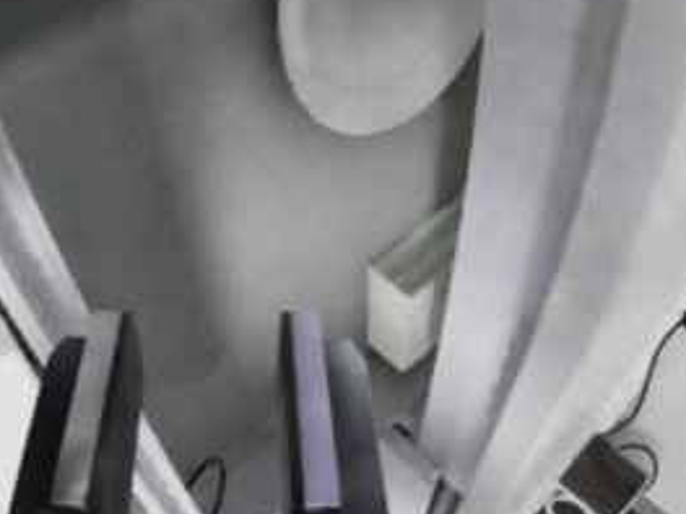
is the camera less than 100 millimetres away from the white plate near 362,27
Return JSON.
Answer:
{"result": false}
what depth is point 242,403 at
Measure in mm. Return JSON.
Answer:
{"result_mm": 498}
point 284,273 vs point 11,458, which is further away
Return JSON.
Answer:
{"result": "point 284,273"}
